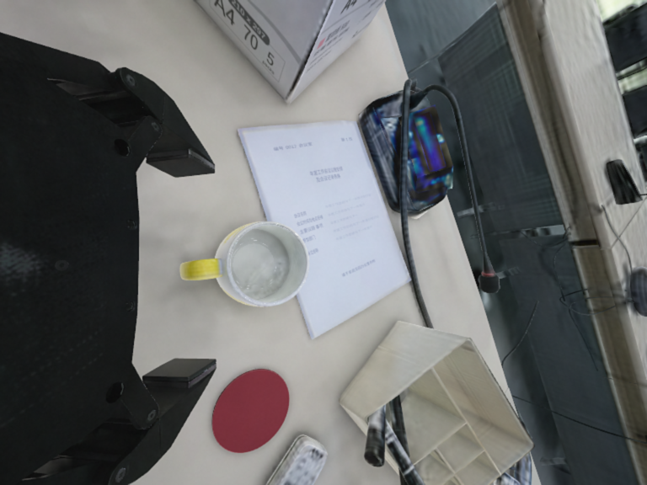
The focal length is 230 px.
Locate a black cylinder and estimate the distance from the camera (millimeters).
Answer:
(397, 450), 288 millimeters

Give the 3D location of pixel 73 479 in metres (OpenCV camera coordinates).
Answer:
(-0.073, 0.069, 0.067)

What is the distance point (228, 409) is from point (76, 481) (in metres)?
0.237

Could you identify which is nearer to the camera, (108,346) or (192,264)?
(108,346)

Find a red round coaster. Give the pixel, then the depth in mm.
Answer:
(261, 392), 285 mm

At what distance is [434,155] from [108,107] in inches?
17.04

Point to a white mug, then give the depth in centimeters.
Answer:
(280, 259), 30.7 centimeters

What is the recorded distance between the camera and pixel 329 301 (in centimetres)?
34.2

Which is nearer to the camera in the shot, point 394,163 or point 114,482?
point 114,482

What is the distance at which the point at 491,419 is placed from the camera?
38.0 cm

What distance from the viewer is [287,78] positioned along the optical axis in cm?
30.8

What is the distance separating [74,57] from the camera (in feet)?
0.238

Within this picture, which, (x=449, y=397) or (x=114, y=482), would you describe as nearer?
(x=114, y=482)

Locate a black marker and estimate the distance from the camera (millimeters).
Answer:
[373,431], 269 millimeters

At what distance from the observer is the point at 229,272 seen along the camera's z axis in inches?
8.02

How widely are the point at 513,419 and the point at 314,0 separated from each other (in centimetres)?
57.7

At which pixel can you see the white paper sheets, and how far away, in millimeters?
(300, 176), 340 millimeters

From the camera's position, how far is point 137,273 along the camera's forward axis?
72 millimetres

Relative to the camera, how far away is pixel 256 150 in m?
0.312

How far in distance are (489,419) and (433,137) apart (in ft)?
1.604

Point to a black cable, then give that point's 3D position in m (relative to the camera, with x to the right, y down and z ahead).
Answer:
(403, 162), at (0.135, -0.135, 0.386)

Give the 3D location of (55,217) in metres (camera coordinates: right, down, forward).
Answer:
(-0.062, -0.006, 0.053)

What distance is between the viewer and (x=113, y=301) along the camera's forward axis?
2.55 inches
